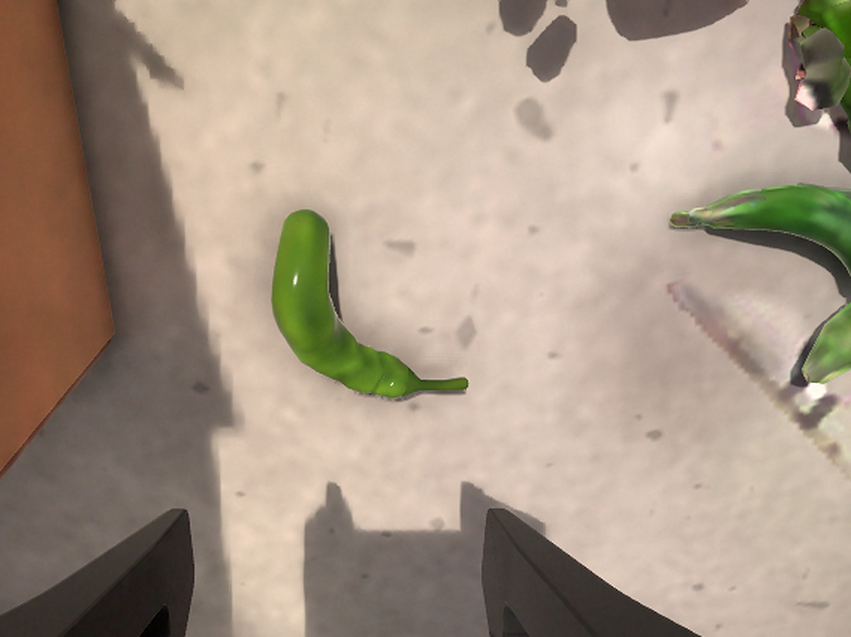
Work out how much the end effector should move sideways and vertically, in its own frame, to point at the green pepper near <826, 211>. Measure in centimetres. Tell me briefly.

You'd move 14.2 centimetres right and 3.0 centimetres up.

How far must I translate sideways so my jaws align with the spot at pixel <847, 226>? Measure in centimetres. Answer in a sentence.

The left-right offset of the spot at pixel <847, 226> with respect to the end effector is 14.9 centimetres right.

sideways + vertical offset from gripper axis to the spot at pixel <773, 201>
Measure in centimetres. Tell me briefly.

It's 12.7 centimetres right and 3.2 centimetres up.

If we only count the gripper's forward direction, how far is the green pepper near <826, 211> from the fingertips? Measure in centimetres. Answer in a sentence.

Along the tool axis, the green pepper near <826, 211> sits beyond the tool tip by 10.8 centimetres.

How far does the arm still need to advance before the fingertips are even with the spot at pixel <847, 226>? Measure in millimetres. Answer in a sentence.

The fingertips would come level with the spot at pixel <847, 226> after a forward move of 108 millimetres.

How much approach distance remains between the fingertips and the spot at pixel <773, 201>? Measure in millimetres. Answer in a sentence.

Ignoring sideways offset, the spot at pixel <773, 201> is ahead of the fingertips along the tool axis by 110 millimetres.

